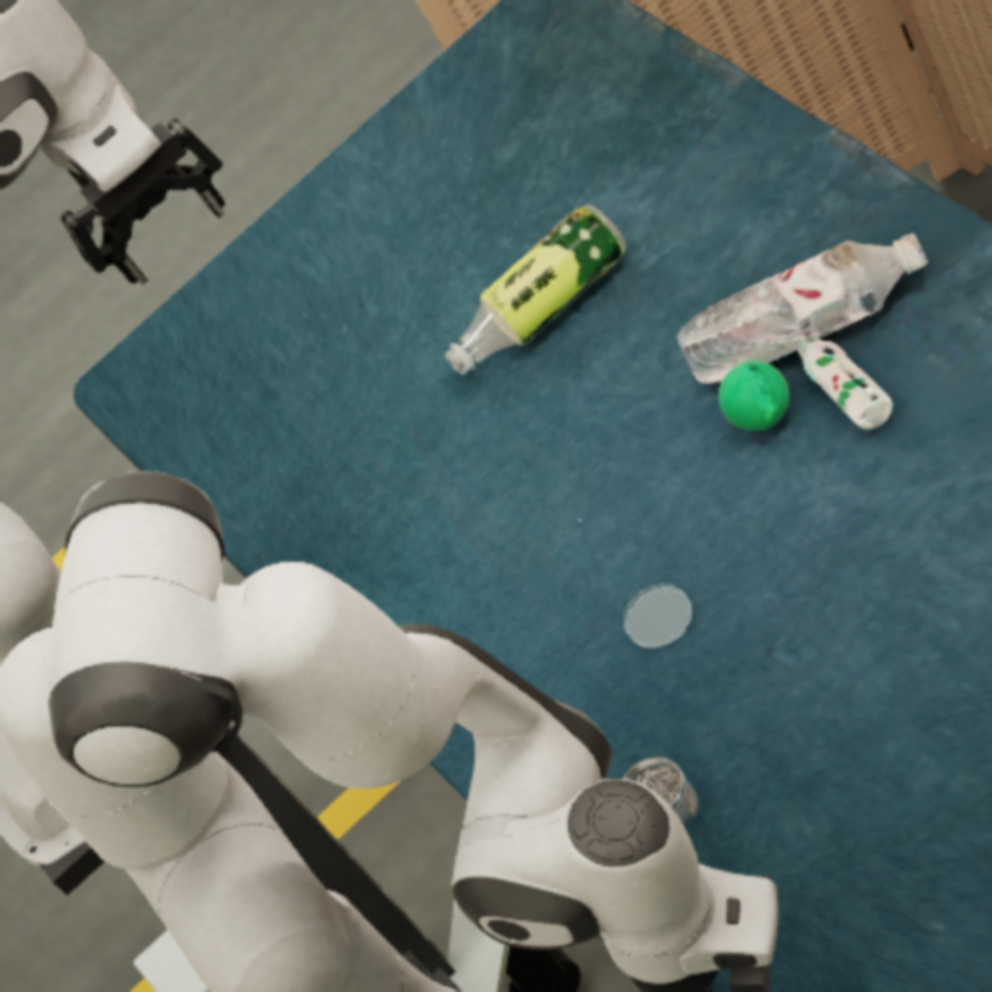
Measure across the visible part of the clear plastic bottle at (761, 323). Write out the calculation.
Actual size ≈ 21.4 cm
Edge pixels: (686, 360), (900, 257)
Size in the image = √((900 − 686)² + (360 − 257)²) = 237 px
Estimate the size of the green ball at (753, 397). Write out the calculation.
Actual size ≈ 6.2 cm
Edge pixels: (753, 360), (753, 429)
Size in the image = 429 − 360 = 69 px
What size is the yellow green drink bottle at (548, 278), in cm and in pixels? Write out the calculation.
Actual size ≈ 19.2 cm
Edge pixels: (465, 354), (612, 221)
Size in the image = √((612 − 465)² + (354 − 221)²) = 198 px
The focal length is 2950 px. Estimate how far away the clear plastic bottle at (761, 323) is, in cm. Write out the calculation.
Depth = focal length × actual size ÷ size in the image = 2950 × 21.4 ÷ 237 = 266.4 cm
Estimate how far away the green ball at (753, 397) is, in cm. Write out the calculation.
Depth = focal length × actual size ÷ size in the image = 2950 × 6.2 ÷ 69 = 265.1 cm
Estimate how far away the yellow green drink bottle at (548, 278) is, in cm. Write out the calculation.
Depth = focal length × actual size ÷ size in the image = 2950 × 19.2 ÷ 198 = 286.1 cm
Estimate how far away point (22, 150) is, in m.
2.419
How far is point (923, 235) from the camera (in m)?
2.738
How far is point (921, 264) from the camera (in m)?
2.678
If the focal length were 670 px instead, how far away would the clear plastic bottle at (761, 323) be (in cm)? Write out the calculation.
Depth = focal length × actual size ÷ size in the image = 670 × 21.4 ÷ 237 = 60.5 cm
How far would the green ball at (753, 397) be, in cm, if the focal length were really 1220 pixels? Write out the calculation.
Depth = focal length × actual size ÷ size in the image = 1220 × 6.2 ÷ 69 = 109.6 cm
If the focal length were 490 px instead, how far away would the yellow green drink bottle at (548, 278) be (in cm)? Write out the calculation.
Depth = focal length × actual size ÷ size in the image = 490 × 19.2 ÷ 198 = 47.5 cm
